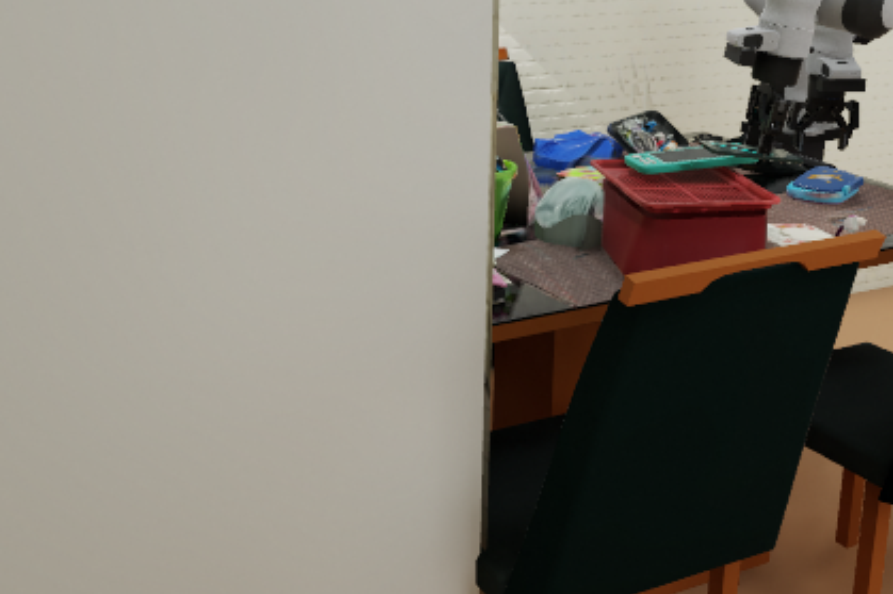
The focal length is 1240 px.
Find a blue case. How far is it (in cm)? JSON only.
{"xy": [819, 186], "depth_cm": 242.3}
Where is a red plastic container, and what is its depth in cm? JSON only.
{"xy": [702, 196], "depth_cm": 203.9}
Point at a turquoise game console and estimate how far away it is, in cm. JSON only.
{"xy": [676, 156], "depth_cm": 215.8}
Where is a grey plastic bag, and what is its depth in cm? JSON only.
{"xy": [563, 216], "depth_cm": 219.6}
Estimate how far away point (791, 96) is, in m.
2.95
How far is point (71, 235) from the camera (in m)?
1.41
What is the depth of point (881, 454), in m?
2.11
